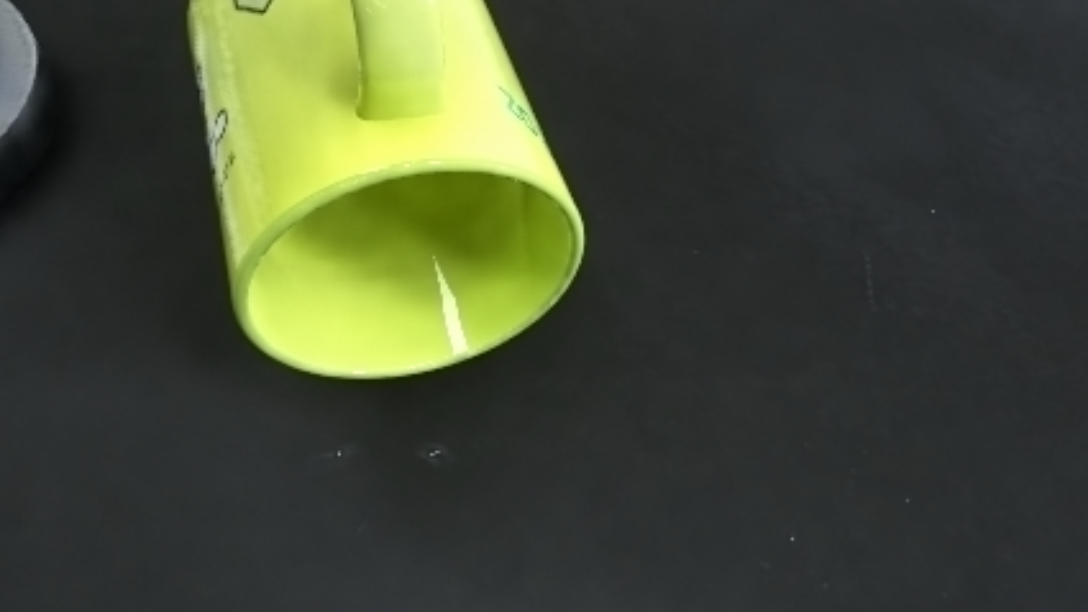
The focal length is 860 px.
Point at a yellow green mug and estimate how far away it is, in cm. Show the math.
Pixel: (331, 8)
Opposite edges: (212, 178), (503, 48)
Span in the image = sqrt((503 - 212)**2 + (178 - 48)**2) = 319 px
Real span ~ 7.7 cm
Depth = focal length * real span / span in the image = 860 * 7.7 / 319 = 20.8 cm
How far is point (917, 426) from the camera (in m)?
0.298
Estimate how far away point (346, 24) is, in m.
0.197
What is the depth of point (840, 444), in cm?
28.9
